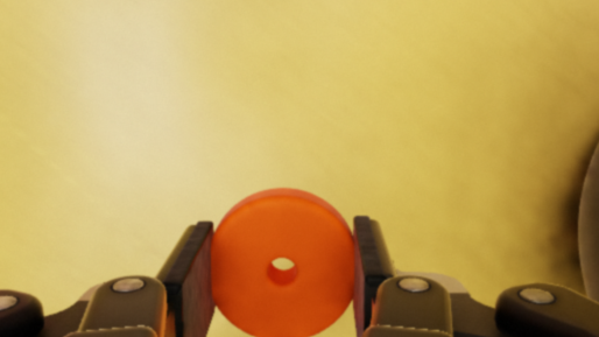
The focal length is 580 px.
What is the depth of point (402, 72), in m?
0.223
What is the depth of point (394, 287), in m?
0.095
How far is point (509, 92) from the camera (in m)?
0.225
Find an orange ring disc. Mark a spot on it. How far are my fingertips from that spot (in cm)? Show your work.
Where the fingertips would meet: at (283, 263), depth ≈ 14.2 cm
Orange ring disc: at (317, 273), depth ≈ 13.6 cm
Ahead = object depth - fingertip depth = 13.6 - 14.2 = -0.6 cm
Right of the fingertips ≈ 0.8 cm
Down from the fingertips ≈ 0.1 cm
Distance = √(ahead² + right² + down²) = √((-0.6)² + 0.8² + 0.1²) = 1.0 cm
